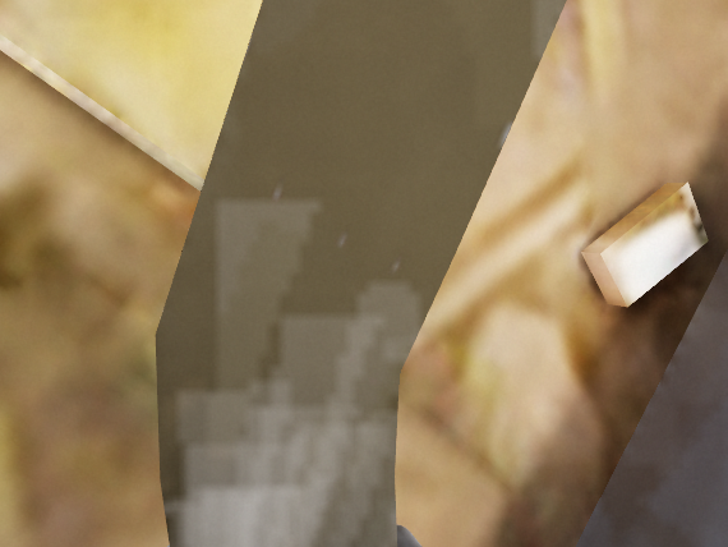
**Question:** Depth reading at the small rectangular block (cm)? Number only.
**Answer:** 25.4

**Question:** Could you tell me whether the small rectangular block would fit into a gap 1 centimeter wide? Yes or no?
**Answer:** No.

